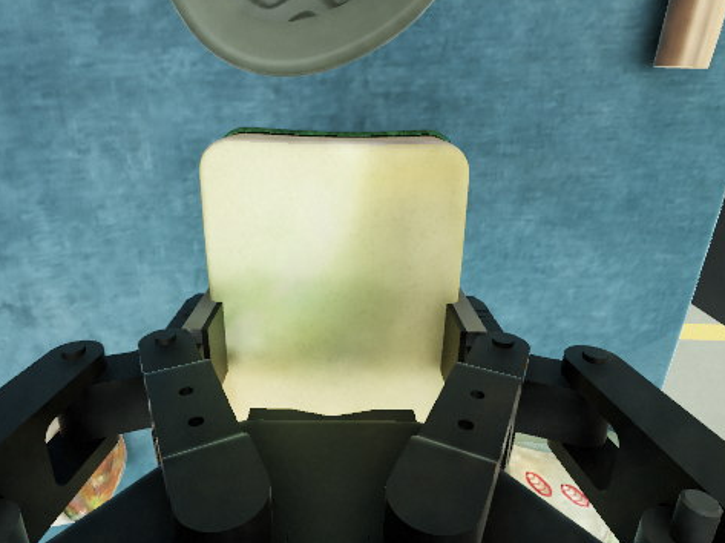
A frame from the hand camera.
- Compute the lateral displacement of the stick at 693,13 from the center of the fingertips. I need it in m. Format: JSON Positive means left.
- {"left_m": -0.164}
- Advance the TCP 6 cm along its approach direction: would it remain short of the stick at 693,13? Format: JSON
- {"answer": true}
